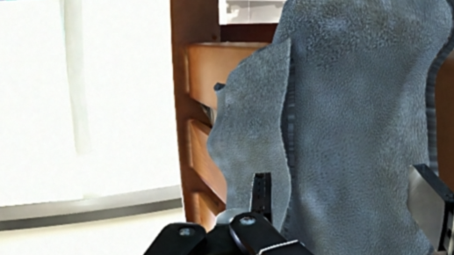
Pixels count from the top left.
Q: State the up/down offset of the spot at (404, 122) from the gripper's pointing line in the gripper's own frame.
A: Up 0.003 m
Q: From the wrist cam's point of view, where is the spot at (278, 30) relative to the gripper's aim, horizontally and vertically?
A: Left 0.018 m, then up 0.052 m
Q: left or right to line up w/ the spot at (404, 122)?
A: Right
